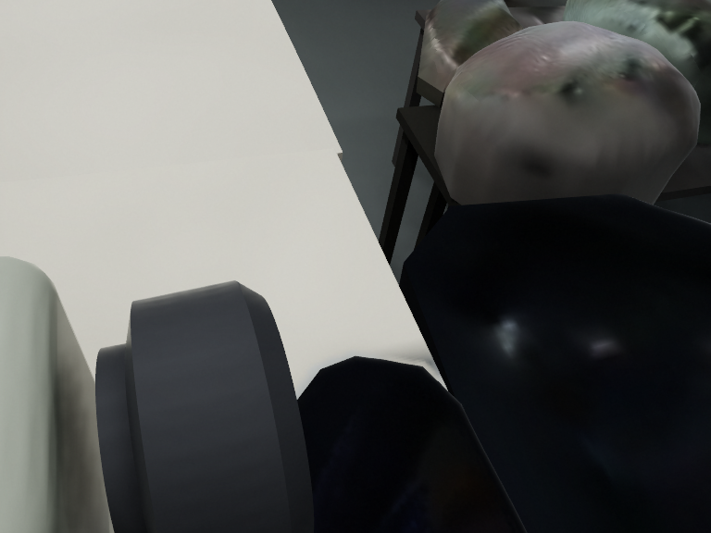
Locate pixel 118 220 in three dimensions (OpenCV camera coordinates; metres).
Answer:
(-0.176, -0.034, 0.427)

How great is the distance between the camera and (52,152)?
0.47 m

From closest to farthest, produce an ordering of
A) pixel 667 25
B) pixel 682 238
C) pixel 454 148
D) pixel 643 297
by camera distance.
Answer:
pixel 643 297, pixel 682 238, pixel 454 148, pixel 667 25

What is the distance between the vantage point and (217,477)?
0.11 metres

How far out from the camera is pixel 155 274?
399mm

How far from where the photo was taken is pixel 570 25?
0.93 metres

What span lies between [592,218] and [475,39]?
690 millimetres

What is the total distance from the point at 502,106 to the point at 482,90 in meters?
0.05

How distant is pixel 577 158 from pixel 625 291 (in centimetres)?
35.4

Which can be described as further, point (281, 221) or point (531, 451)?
point (281, 221)

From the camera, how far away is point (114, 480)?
4.52 inches

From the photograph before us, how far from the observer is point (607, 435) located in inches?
16.39

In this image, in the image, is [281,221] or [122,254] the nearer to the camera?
[122,254]

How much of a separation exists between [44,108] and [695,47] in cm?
110.7

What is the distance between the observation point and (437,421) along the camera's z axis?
12.76 inches

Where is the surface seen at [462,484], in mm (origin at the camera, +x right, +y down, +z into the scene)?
(56, 115, 302)

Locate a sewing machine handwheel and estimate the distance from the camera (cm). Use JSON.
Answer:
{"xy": [221, 442], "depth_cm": 11.1}

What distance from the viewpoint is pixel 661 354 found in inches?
18.54
